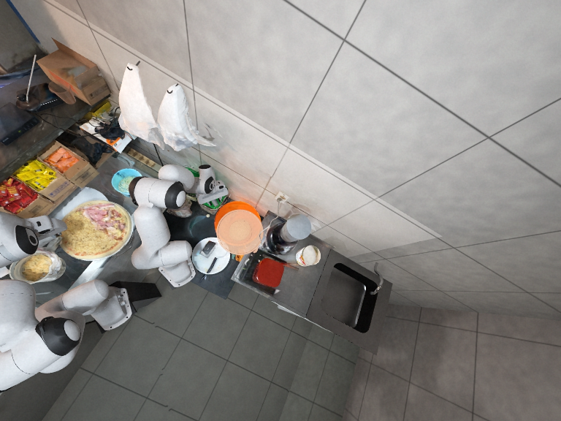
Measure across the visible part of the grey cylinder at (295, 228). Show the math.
Actual size ≈ 14.5 cm
Opposite edges: (287, 220), (304, 238)
Size in pixels = √((304 - 287)² + (238 - 220)²) = 25 px
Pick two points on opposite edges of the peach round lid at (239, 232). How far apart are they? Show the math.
Actual size ≈ 32.1 cm
Opposite edges: (239, 209), (239, 255)
Size in pixels = 255 - 209 = 46 px
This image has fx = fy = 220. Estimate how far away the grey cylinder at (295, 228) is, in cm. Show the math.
Distance from the camera = focal length · actual size / size in pixels = 220 · 14.5 / 25 = 127.6 cm
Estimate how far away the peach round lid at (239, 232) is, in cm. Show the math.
Distance from the camera = focal length · actual size / size in pixels = 220 · 32.1 / 46 = 153.5 cm
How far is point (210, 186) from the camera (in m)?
1.258
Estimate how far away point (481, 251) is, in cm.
98.9
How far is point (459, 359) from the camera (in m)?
1.511
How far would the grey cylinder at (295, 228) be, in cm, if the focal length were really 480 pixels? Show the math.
Distance from the camera = focal length · actual size / size in pixels = 480 · 14.5 / 25 = 278.4 cm
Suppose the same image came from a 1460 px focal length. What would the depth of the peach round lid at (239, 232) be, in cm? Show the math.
Distance from the camera = focal length · actual size / size in pixels = 1460 · 32.1 / 46 = 1018.8 cm
